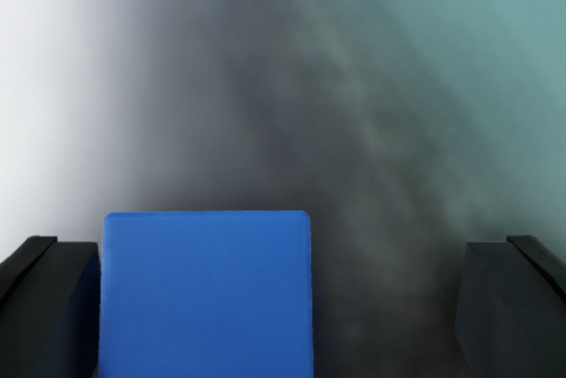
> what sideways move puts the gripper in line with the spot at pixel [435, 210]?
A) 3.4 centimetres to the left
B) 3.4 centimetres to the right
B
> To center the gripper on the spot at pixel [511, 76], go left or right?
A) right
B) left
A
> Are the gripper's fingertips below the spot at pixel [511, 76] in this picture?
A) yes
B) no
A
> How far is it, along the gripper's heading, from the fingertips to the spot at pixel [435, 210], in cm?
1.2 centimetres
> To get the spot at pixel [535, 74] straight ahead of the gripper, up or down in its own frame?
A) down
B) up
B
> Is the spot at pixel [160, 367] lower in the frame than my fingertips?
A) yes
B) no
A
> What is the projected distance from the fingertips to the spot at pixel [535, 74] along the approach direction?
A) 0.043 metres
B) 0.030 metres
B
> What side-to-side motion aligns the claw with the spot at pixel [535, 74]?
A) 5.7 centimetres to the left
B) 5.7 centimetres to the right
B
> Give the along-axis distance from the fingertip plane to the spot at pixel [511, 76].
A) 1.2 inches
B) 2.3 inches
A
